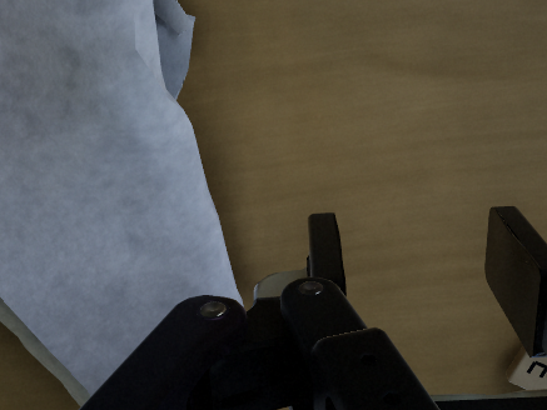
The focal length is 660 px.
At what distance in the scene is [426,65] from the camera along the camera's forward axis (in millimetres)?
200

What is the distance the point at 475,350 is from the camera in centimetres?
24.3

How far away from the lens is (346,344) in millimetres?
101

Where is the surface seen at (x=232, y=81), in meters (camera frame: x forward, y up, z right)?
(0.204, 0.038, -0.012)

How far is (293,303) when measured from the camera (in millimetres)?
122

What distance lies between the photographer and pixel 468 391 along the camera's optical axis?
0.250 metres

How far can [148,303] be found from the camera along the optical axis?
21.3 cm

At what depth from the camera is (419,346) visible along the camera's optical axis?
0.242 meters

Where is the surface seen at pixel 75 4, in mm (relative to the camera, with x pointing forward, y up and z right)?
(159, 48, -47)

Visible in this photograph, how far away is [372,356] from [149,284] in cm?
12.4

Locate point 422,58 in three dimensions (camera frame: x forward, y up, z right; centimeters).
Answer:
(19.9, 4.6, 4.7)

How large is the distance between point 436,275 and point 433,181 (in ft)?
0.118

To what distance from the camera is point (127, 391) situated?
102mm

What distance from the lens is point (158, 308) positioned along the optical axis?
0.703 feet
